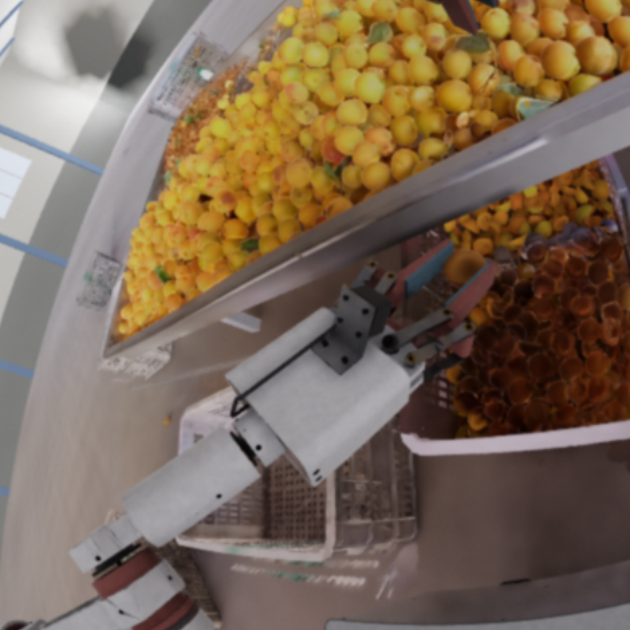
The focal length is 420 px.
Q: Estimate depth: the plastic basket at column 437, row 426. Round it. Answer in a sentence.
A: The plastic basket at column 437, row 426 sits 58 cm from the camera.
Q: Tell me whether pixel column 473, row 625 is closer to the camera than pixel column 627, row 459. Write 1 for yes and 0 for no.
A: 1
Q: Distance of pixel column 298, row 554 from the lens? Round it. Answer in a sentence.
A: The camera sees pixel column 298, row 554 at a depth of 58 cm.
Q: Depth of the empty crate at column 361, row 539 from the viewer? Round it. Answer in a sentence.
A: From where the picture was taken, the empty crate at column 361, row 539 is about 60 cm away.
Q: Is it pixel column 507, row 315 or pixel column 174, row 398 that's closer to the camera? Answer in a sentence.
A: Out of pixel column 507, row 315 and pixel column 174, row 398, closest to the camera is pixel column 507, row 315.
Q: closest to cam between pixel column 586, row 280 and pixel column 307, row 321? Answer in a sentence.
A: Comparing pixel column 586, row 280 with pixel column 307, row 321, the nearer to the camera is pixel column 307, row 321.
